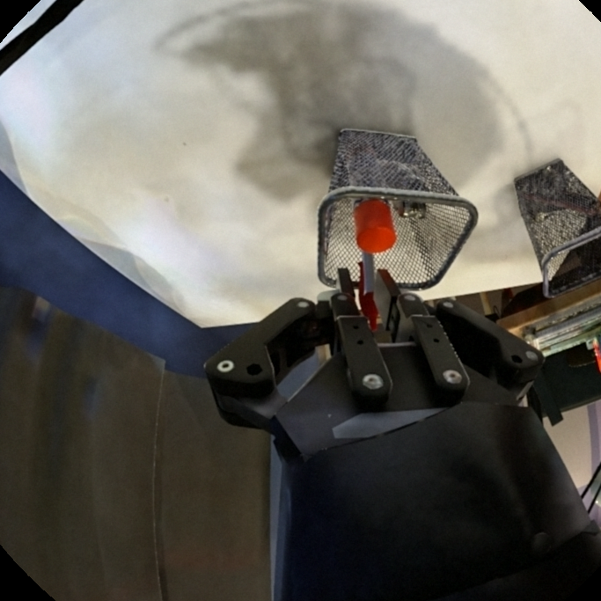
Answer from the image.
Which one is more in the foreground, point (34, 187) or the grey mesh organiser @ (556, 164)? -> The grey mesh organiser @ (556, 164)
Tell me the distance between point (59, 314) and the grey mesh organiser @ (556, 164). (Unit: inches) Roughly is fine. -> ~22 inches
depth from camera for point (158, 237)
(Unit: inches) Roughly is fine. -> ~13 inches
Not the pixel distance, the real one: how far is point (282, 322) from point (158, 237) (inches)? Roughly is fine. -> ~12 inches
